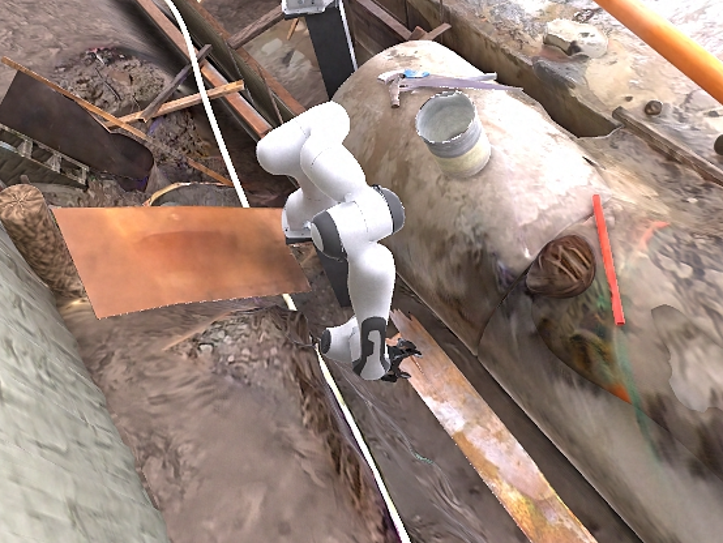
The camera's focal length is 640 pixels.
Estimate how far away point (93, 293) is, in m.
1.48
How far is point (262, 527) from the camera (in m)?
1.39
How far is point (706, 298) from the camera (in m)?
1.57
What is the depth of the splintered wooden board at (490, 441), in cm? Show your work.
True span ≈ 14.5 cm
Opposite edges: (468, 460), (507, 428)
Apparent span = √((507 − 468)² + (460 − 428)²) = 50 px
Distance from the camera = focal length × true span ÷ apparent span = 640 × 14.5 ÷ 50 = 185.6 cm
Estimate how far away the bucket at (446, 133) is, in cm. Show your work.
True span ≈ 26.5 cm
Opposite edges: (434, 95), (474, 174)
Apparent span = √((474 − 434)² + (174 − 95)²) = 89 px
Distance from the camera = focal length × true span ÷ apparent span = 640 × 26.5 ÷ 89 = 190.6 cm
